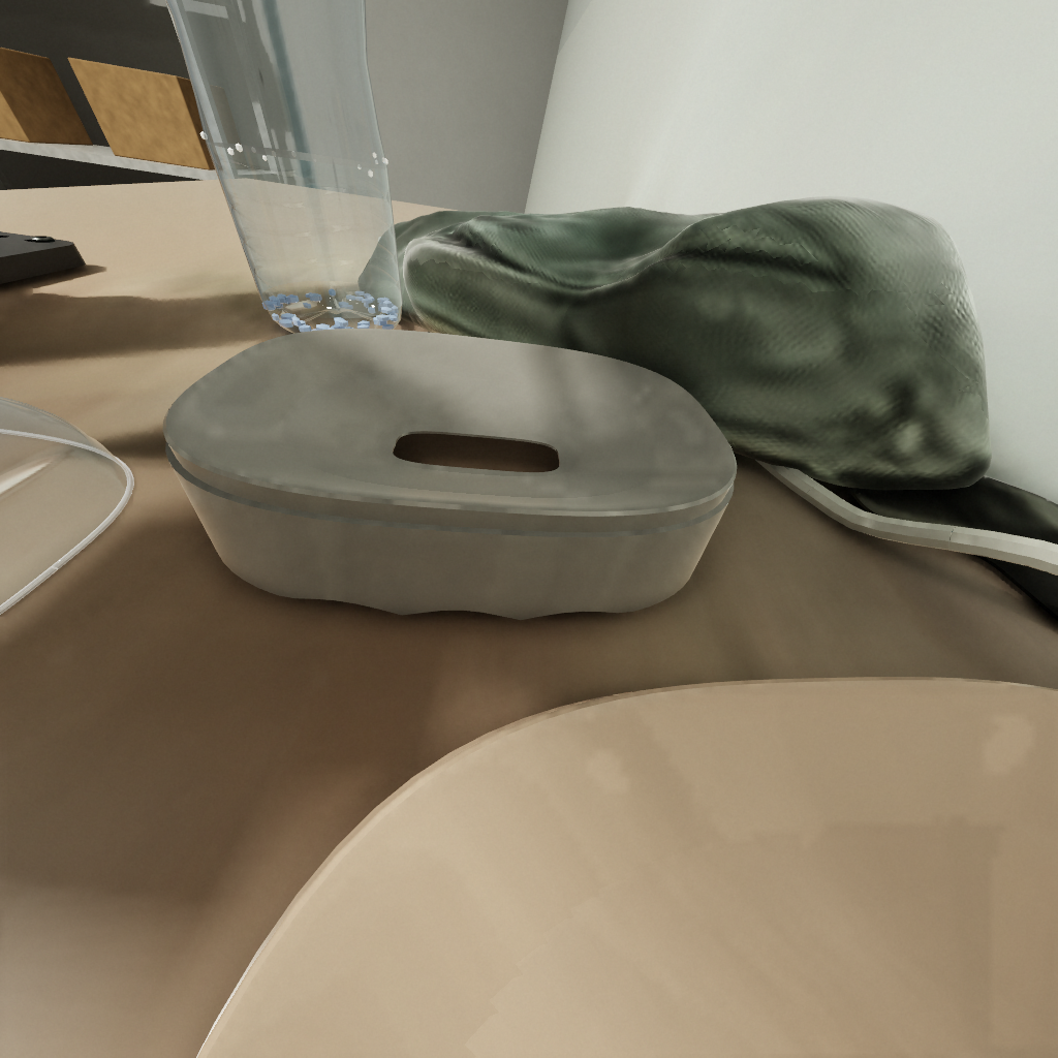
To grasp the grey oval container near (654, 510), what opening width is needed?
A: 29.4 cm B: 11.2 cm C: 18.1 cm
Answer:
B
